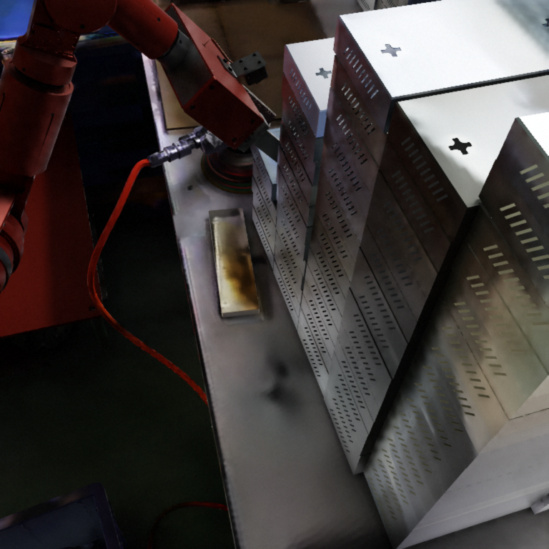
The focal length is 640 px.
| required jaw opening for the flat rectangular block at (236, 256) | 4.8 cm |
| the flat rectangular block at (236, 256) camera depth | 83.1 cm |
